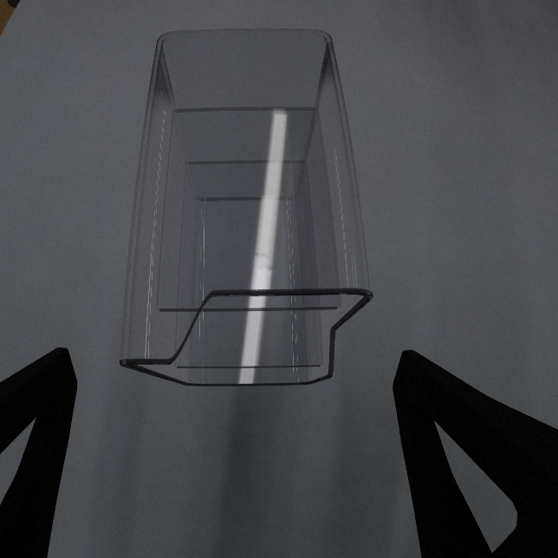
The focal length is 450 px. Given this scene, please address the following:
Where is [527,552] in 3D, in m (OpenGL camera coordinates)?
(0.042, -0.045, -0.058)

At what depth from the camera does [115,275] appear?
226 mm

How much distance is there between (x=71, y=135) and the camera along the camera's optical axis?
0.246 m

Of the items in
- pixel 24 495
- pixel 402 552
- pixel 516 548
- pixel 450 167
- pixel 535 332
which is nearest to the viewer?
pixel 516 548

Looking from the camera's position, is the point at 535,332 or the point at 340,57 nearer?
the point at 535,332

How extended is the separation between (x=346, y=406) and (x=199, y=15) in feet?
0.883

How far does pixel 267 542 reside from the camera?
198mm

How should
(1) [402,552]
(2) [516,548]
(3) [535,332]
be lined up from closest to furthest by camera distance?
(2) [516,548], (1) [402,552], (3) [535,332]

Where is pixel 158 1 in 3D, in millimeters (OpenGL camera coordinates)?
(-85, 203, -278)

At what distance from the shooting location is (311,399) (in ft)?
0.715

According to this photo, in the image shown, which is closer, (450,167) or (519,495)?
(519,495)

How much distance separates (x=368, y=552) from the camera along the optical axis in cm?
19.9

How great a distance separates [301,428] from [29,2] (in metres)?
0.368

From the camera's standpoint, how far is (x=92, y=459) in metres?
0.202

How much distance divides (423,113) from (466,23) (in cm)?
11.0

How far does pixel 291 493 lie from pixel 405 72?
0.263 m

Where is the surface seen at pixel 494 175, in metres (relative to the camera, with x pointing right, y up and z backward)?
(0.136, 0.063, -0.257)

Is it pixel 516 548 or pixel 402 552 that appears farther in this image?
pixel 402 552

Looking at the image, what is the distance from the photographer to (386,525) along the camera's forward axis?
204 millimetres

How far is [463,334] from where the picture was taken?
0.758ft

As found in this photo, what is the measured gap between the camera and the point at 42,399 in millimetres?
91

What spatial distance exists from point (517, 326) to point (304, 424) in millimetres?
133

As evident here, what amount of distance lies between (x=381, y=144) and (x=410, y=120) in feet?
0.095
